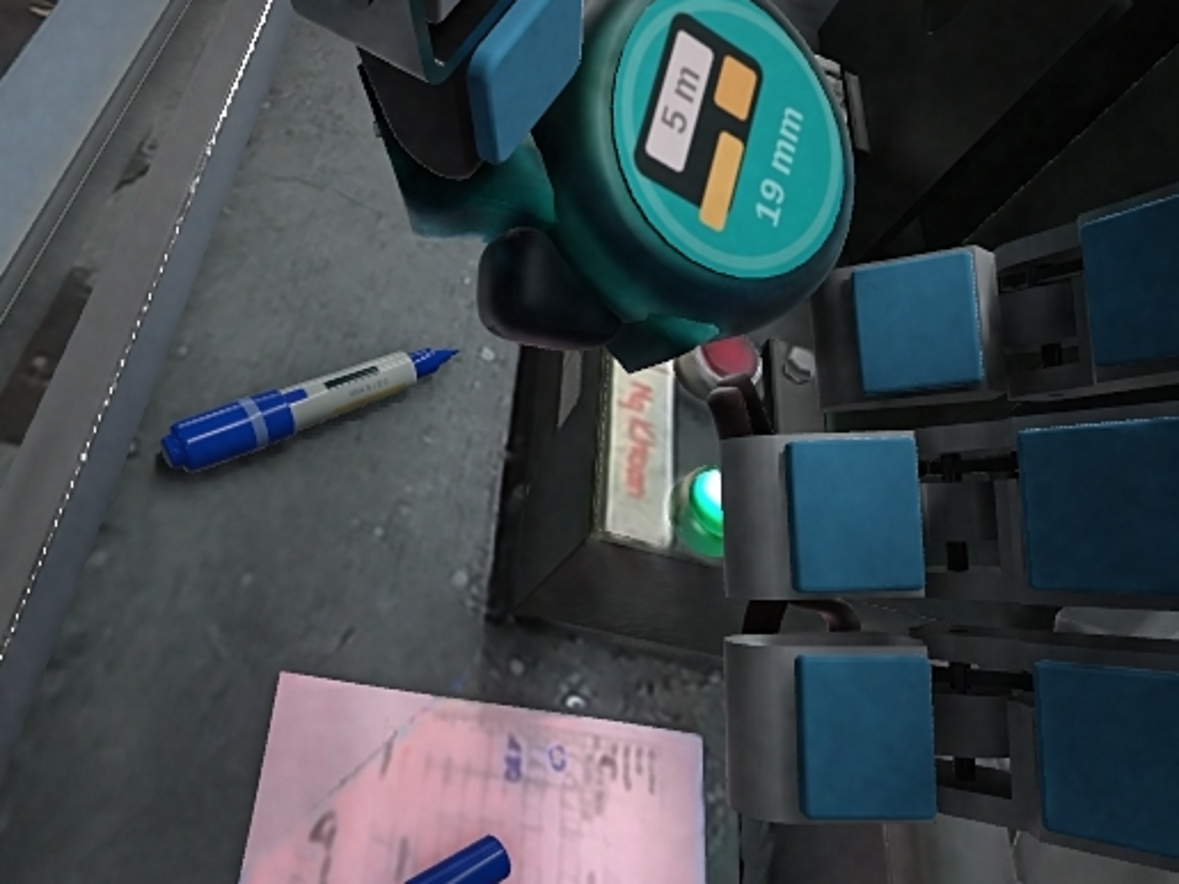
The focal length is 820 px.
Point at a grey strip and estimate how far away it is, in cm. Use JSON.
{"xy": [67, 463], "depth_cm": 25.4}
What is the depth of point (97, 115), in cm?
35.6
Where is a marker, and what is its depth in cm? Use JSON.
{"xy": [278, 411], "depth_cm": 31.7}
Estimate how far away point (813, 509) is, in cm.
11.7
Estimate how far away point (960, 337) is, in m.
0.134
